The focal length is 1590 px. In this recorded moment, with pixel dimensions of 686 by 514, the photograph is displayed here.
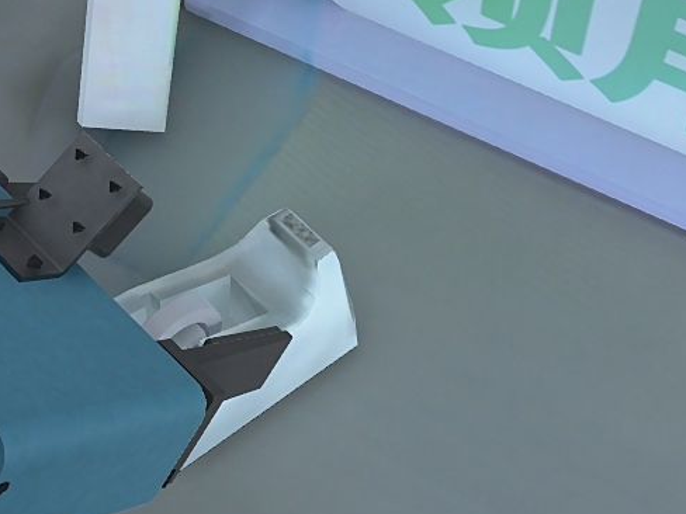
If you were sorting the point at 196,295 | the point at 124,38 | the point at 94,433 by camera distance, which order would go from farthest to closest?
the point at 124,38 > the point at 196,295 > the point at 94,433

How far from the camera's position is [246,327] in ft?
1.957

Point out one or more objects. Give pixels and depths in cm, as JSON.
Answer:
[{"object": "white slab", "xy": [123, 21], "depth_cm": 64.5}]

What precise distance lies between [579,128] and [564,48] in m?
0.041

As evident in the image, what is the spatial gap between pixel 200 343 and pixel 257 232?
0.194 ft

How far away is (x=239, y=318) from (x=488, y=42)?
7.33 inches

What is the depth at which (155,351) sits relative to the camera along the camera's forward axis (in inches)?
18.01

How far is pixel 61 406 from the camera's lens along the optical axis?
1.341ft

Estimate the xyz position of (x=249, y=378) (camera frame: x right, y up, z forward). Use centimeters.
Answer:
(-3.1, -4.1, 53.2)

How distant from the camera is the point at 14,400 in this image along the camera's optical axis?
40.0 cm

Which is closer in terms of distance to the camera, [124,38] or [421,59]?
[124,38]

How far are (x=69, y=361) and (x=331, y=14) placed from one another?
36.2 cm

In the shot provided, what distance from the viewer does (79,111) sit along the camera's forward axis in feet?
2.310

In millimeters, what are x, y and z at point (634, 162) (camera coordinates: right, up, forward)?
(130, 42, 710)

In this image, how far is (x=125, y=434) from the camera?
425 mm

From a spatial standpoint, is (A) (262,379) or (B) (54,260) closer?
(B) (54,260)

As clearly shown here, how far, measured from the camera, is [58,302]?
45.1 cm

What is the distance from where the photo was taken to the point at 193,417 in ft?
1.477
